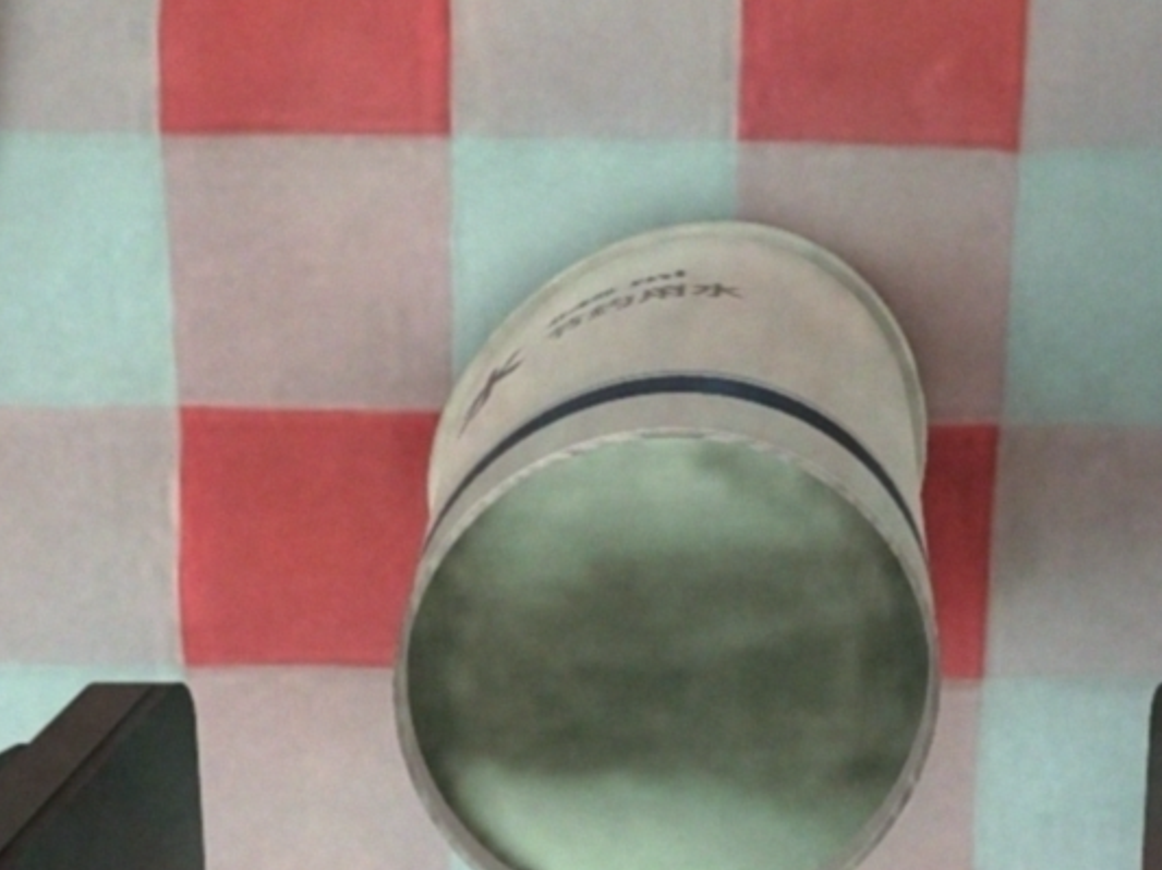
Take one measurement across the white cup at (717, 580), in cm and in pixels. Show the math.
Real size ≈ 4.9 cm
Endpoints: (408, 599), (928, 568)
Apparent size = √((928 - 408)² + (599 - 568)²) = 521 px
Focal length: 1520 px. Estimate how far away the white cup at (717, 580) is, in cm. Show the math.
Distance from the camera = focal length × real size / apparent size = 1520 × 4.9 / 521 = 14.3 cm
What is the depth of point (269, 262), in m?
0.22
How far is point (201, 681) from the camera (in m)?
0.23
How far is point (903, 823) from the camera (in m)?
0.24
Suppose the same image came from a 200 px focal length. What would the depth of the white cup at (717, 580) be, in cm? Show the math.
Distance from the camera = focal length × real size / apparent size = 200 × 4.9 / 521 = 1.9 cm
